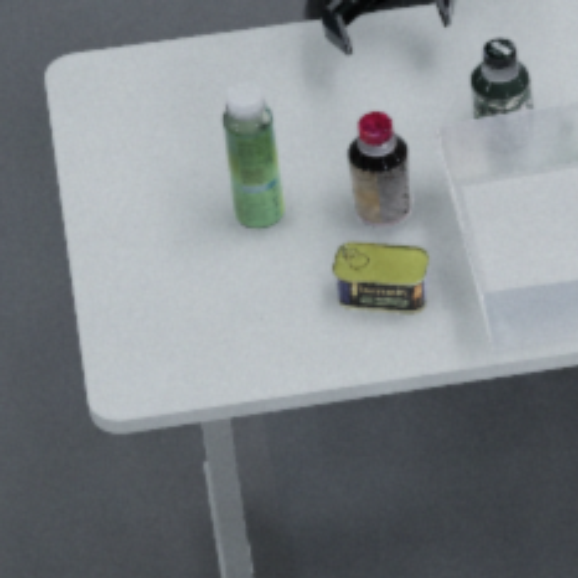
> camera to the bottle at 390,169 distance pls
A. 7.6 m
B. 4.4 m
B
